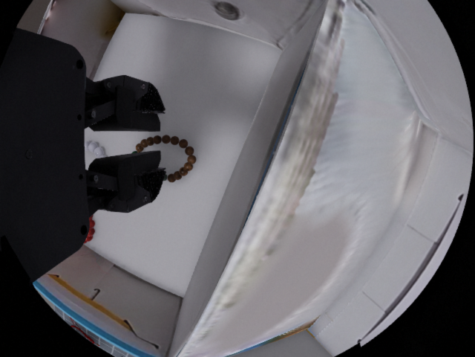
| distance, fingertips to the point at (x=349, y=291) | 32 centimeters |
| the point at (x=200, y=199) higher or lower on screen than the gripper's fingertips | lower |
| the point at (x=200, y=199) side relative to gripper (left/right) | right |
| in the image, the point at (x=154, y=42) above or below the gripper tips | above |
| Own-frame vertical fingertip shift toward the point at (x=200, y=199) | down |
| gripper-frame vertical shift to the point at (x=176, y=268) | 16 centimeters down |
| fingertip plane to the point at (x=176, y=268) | 2 centimeters |
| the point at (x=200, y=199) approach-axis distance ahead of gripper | 2 centimeters |
